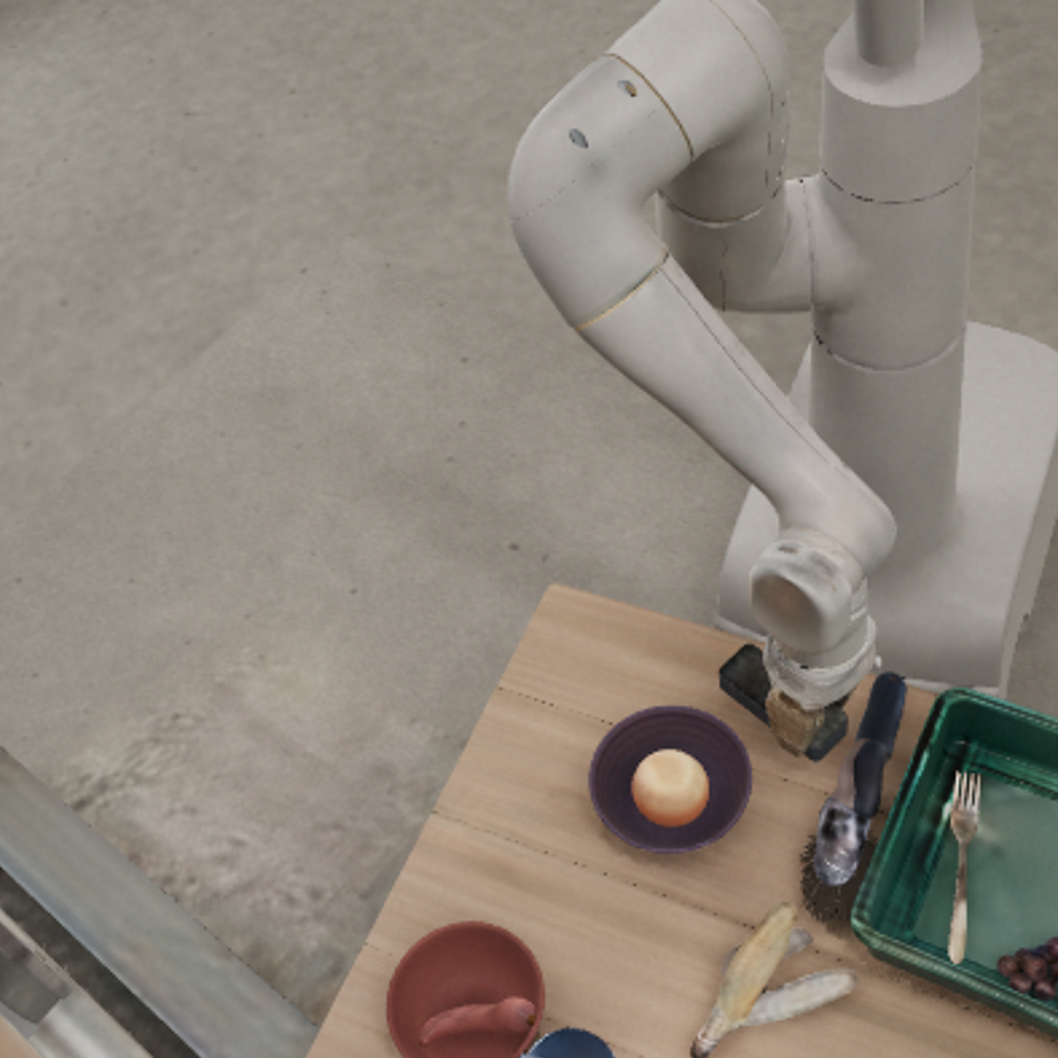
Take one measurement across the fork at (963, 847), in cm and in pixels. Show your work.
True span ≈ 17.6 cm
Opposite edges: (962, 958), (965, 773)
Span in pixels = √((965 − 962)² + (958 − 773)²) = 185 px
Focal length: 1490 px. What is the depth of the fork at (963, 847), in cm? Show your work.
Depth = focal length × true span / span in pixels = 1490 × 17.6 / 185 = 141.8 cm
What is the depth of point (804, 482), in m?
1.16
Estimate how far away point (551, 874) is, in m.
1.45
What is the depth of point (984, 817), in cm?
140.8
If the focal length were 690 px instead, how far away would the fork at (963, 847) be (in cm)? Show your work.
Depth = focal length × true span / span in pixels = 690 × 17.6 / 185 = 65.6 cm
